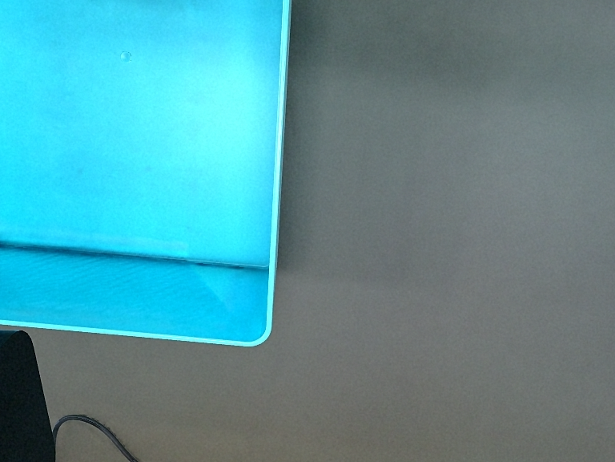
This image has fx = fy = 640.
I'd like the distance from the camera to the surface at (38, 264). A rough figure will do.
About 48cm from the camera.
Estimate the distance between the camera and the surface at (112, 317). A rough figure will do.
Estimated at 42cm.
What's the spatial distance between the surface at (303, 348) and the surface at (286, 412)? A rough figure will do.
roughly 6cm
